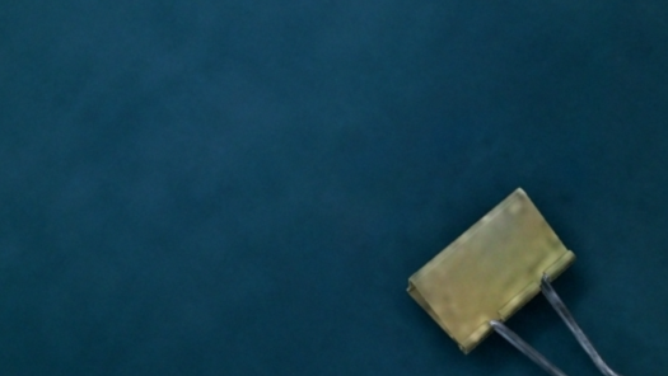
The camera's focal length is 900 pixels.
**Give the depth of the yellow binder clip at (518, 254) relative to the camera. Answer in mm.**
around 195 mm

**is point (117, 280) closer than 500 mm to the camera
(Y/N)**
Y

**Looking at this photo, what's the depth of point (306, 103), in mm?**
around 231 mm

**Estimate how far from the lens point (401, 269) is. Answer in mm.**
around 207 mm

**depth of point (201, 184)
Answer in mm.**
around 226 mm

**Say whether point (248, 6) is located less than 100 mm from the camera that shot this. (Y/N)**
N

